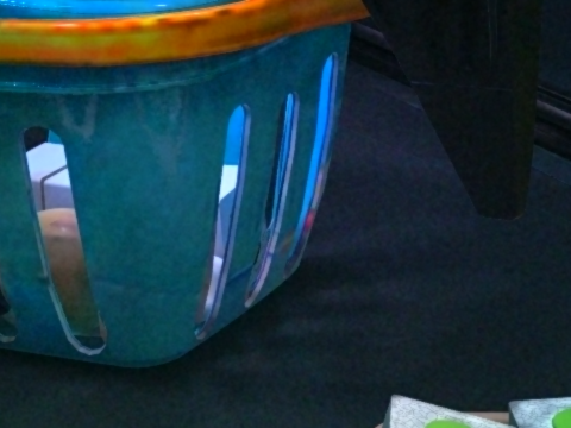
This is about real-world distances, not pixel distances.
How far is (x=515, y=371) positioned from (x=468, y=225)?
13.7cm

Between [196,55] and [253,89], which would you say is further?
[253,89]

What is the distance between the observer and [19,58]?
704 millimetres

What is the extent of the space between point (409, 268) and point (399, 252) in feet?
0.053

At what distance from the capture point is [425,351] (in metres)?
0.790

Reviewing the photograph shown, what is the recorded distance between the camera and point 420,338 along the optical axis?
80.0cm

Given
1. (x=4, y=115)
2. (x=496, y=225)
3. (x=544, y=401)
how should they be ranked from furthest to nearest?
(x=496, y=225) > (x=4, y=115) > (x=544, y=401)

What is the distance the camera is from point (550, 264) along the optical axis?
860mm

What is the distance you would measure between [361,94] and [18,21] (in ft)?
1.249

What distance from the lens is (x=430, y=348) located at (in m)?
0.791

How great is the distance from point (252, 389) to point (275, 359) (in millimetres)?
24

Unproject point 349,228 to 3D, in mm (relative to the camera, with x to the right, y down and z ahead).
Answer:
(23, 5, 902)

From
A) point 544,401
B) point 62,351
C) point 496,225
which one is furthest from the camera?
point 496,225

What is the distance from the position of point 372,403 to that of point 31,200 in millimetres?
121

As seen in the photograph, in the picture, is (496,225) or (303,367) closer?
(303,367)

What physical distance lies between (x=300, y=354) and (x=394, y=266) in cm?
8.4

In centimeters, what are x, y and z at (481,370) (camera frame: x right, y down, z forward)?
(6.2, 4.9, 77.3)

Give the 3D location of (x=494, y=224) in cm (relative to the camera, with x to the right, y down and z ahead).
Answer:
(7.6, 0.4, 90.1)

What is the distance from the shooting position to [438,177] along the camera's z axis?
0.954 m

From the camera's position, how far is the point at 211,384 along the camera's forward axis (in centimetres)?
77.1

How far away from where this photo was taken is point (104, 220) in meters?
0.740

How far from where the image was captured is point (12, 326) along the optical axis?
32.12 inches

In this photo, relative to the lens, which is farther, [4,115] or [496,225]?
[496,225]
